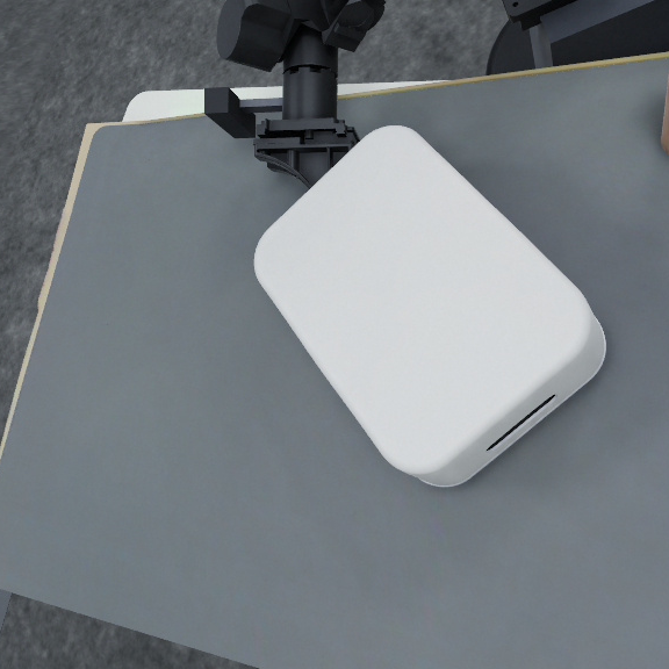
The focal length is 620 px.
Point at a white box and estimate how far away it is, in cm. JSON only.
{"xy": [397, 289], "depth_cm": 50.8}
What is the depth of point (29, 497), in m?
0.748
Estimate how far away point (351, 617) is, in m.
0.553
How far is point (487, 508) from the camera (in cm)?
53.3
